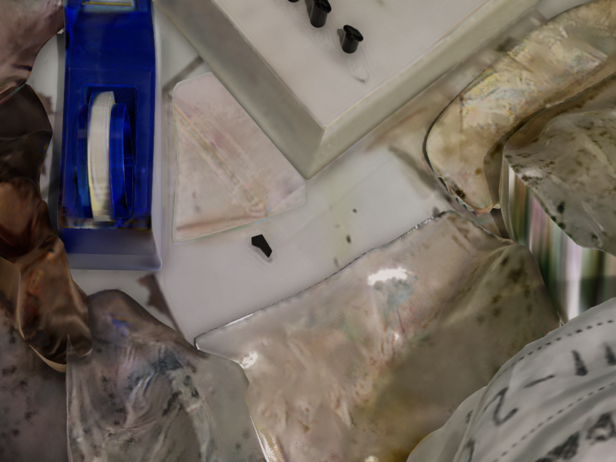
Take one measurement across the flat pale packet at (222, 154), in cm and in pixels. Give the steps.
True span ≈ 11.2 cm
Endpoints: (198, 75), (243, 224)
Apparent span = √((243 - 198)² + (224 - 75)²) = 156 px
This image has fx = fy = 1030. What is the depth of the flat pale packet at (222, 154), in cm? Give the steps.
Distance = focal length · true span / apparent span = 1030 · 11.2 / 156 = 73.9 cm
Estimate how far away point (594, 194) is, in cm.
62.2
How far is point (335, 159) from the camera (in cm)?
71.3
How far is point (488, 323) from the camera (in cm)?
66.5
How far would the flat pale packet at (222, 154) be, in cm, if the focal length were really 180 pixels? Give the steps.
Distance = focal length · true span / apparent span = 180 · 11.2 / 156 = 12.9 cm
